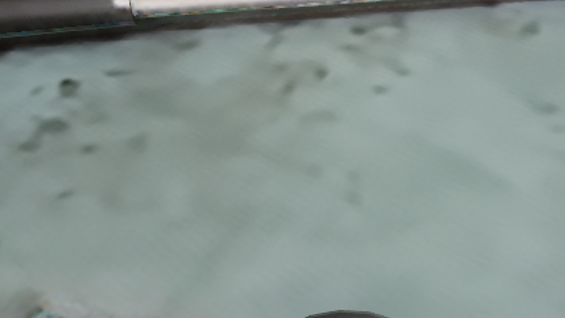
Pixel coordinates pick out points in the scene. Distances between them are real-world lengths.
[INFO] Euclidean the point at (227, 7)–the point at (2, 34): 6.8cm
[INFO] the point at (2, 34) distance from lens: 19.8cm
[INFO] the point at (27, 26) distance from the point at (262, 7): 7.0cm
